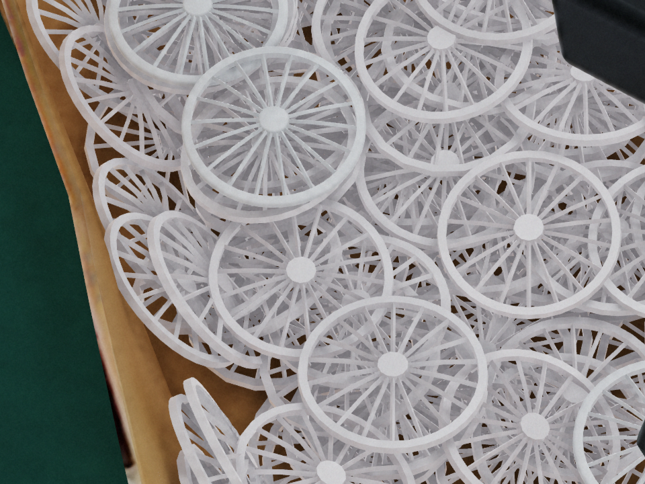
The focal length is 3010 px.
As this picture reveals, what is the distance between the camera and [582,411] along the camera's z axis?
0.819 metres

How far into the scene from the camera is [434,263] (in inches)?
33.33

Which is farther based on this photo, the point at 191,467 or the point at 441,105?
the point at 441,105

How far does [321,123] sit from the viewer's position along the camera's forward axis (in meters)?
0.846

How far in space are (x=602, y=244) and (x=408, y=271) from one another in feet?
0.203

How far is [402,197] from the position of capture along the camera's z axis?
866 millimetres

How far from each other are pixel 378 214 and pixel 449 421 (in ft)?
0.246

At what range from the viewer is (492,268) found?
0.843 meters

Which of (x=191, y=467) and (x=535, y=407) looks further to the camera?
(x=535, y=407)

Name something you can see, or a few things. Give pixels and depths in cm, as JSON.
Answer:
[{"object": "white spoked disc", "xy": [388, 365], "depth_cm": 81.7}, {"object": "white spoked wheel", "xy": [430, 30], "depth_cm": 87.1}]

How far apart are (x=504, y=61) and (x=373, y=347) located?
106 mm

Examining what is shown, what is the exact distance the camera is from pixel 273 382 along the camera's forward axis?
0.845 metres

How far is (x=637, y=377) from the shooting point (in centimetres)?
85.4

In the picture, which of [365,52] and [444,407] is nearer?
[444,407]

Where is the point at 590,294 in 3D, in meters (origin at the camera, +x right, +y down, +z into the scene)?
(0.075, 0.015, 0.840)

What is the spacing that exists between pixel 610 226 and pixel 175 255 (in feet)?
0.404

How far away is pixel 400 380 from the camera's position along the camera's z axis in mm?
815

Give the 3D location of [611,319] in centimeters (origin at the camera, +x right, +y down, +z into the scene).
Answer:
(8.3, 2.2, 86.5)
